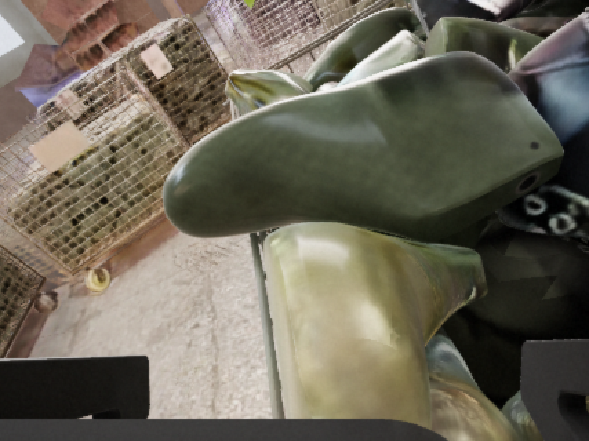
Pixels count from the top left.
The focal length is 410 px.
Tell me the distance between the camera and pixel <460, 404>. Measure in inches.
approximately 7 inches
What's the range from the camera to pixel <371, 117>? Measure in inches.
approximately 11 inches
If I'm looking through this camera, how far away is pixel <446, 219>? Measure in inches.
approximately 9 inches
